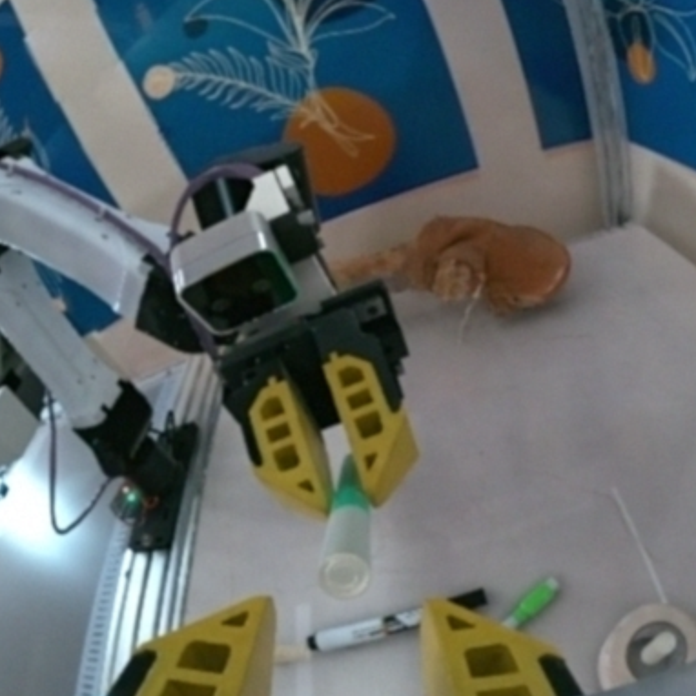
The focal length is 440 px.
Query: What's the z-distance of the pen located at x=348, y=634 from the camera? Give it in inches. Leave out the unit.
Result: 11.2
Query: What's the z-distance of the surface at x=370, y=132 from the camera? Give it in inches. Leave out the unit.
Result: 22.9
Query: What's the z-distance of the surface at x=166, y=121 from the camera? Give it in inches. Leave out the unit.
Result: 21.5
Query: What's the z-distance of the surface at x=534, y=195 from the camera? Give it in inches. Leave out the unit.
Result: 25.3
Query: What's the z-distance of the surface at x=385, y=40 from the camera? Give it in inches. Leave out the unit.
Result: 19.8
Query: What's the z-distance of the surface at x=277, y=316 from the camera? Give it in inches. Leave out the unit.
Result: 8.7
